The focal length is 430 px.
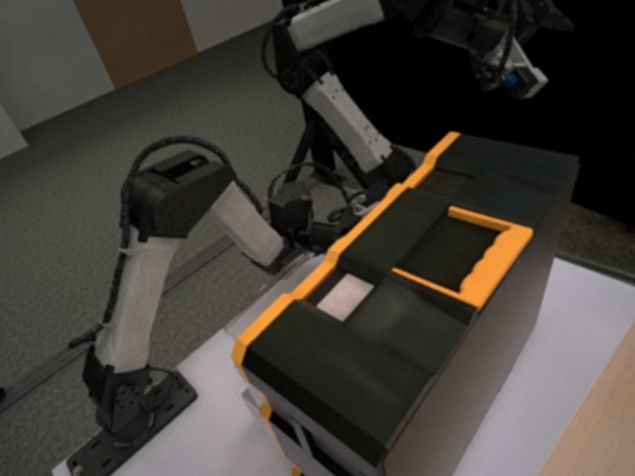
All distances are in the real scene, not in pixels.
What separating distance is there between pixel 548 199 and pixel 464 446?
309 millimetres

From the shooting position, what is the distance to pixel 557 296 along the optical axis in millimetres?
719

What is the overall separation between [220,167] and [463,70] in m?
1.548

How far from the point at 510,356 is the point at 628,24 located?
1.232 metres

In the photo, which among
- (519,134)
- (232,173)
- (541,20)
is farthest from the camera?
(519,134)

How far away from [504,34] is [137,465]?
2.672 feet

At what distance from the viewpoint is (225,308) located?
1.587 m

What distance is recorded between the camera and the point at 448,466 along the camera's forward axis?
1.602ft

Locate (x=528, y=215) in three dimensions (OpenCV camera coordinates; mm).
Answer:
(203, -22, 422)

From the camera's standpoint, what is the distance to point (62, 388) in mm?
1429

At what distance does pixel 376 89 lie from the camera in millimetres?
2144

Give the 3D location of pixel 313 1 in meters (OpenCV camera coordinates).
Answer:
(-0.008, -0.391, 0.702)

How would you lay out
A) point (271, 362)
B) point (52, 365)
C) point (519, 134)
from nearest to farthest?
point (271, 362)
point (52, 365)
point (519, 134)

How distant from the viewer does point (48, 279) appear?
1885 mm

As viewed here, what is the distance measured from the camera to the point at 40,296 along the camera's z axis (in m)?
1.806

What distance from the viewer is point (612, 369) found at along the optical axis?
0.638 meters

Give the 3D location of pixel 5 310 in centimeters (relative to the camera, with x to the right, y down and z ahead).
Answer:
(-134.2, 31.2, 177.2)

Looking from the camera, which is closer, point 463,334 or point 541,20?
point 463,334

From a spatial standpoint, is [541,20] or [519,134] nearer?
[541,20]

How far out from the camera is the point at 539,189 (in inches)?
17.58

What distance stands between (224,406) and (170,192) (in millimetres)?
357

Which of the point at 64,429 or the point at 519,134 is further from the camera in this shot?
the point at 519,134

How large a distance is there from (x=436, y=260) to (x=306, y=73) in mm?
502
